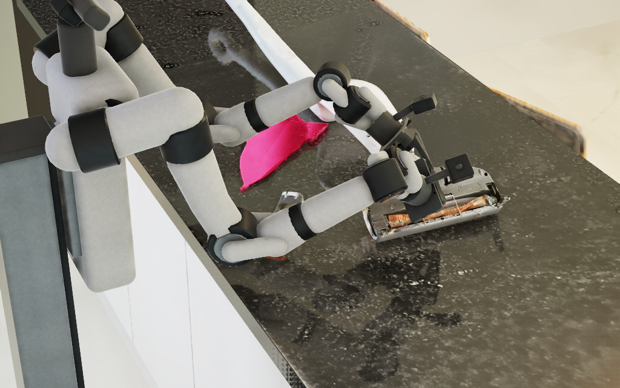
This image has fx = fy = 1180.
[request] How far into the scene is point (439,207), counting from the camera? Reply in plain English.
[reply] Roughly 2.10 metres.
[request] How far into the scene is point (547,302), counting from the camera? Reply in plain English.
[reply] Roughly 2.04 metres.
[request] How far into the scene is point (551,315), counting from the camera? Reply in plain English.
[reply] Roughly 2.01 metres.
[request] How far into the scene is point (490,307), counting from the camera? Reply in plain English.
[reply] Roughly 2.03 metres.
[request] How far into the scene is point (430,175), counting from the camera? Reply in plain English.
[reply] Roughly 2.09 metres.
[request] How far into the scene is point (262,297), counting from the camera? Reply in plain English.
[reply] Roughly 2.05 metres.
